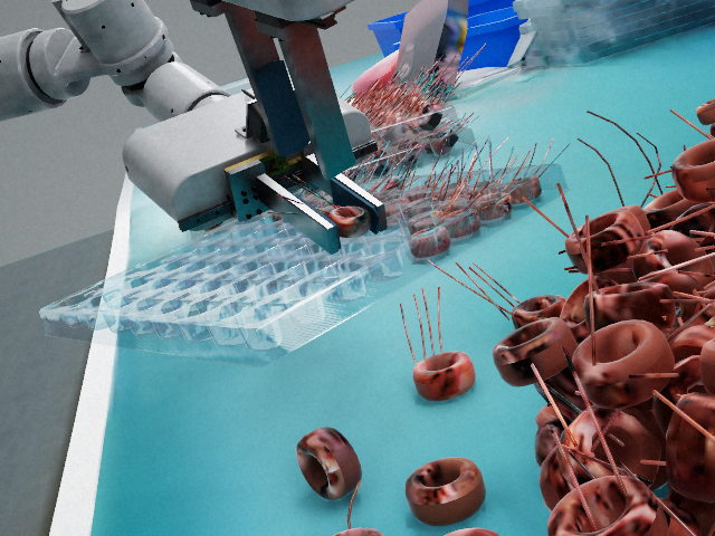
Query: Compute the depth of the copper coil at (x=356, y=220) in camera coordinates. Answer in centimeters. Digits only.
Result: 62.6
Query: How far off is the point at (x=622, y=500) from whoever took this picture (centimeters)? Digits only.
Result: 23.2
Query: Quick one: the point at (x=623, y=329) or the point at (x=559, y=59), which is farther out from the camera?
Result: point at (x=559, y=59)
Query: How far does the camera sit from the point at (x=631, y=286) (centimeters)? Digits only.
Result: 31.2
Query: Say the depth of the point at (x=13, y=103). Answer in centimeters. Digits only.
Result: 87.5
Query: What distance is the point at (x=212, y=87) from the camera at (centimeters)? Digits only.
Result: 77.9
